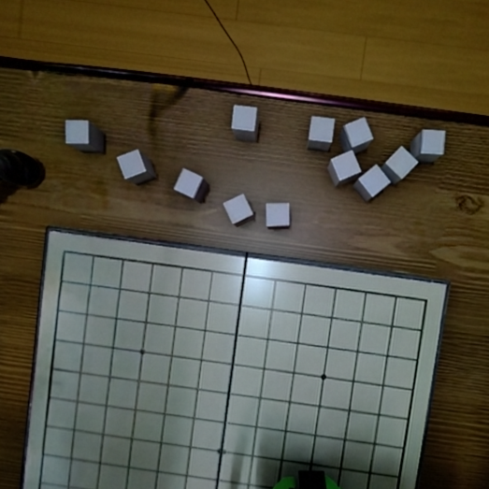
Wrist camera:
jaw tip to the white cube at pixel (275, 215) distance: 0.12 metres.
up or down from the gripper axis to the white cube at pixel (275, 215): Up.
